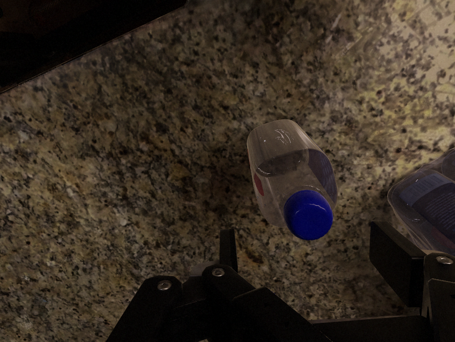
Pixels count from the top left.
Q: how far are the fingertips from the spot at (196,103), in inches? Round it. 9 inches from the fingertips.
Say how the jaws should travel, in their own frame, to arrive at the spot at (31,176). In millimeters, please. The hand-frame displacement from the fingertips to the spot at (31,176) is 275 millimeters to the left, 23 millimeters down and 230 millimeters forward.
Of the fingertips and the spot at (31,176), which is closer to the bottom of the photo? The fingertips are closer to the bottom edge than the spot at (31,176).
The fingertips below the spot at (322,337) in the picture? No.
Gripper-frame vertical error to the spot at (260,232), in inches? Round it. The up/down move of the end effector in its own frame that lines it up with the spot at (260,232) is 4 inches down.
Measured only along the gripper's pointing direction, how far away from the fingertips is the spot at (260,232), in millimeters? About 236 millimeters.
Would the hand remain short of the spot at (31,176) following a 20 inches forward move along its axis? no
